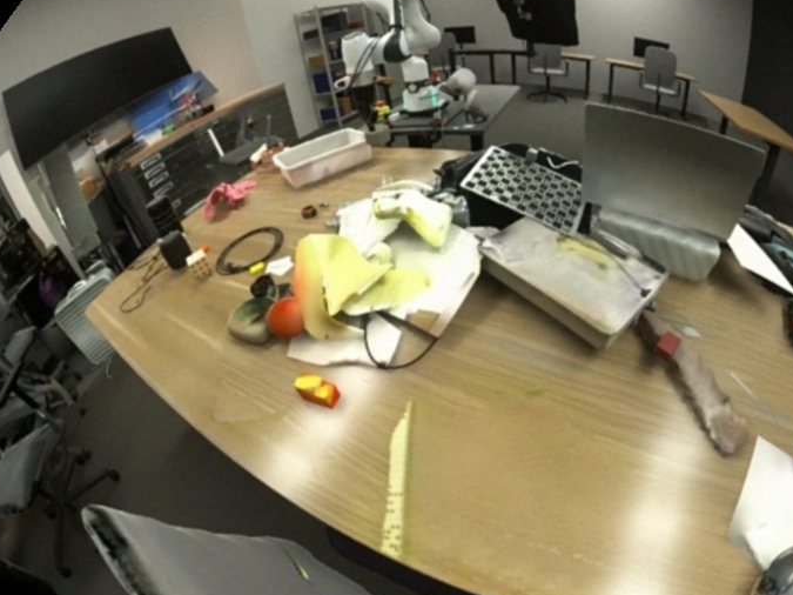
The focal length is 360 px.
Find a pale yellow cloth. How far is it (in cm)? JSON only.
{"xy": [336, 271], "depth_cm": 59.9}
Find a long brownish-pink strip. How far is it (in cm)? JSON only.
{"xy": [692, 381], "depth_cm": 45.7}
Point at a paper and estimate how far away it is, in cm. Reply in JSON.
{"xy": [313, 352], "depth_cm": 62.1}
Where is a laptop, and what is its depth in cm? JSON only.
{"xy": [626, 152], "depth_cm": 54.4}
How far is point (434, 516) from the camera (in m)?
0.409
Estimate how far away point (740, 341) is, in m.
0.520
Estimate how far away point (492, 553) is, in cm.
36.8
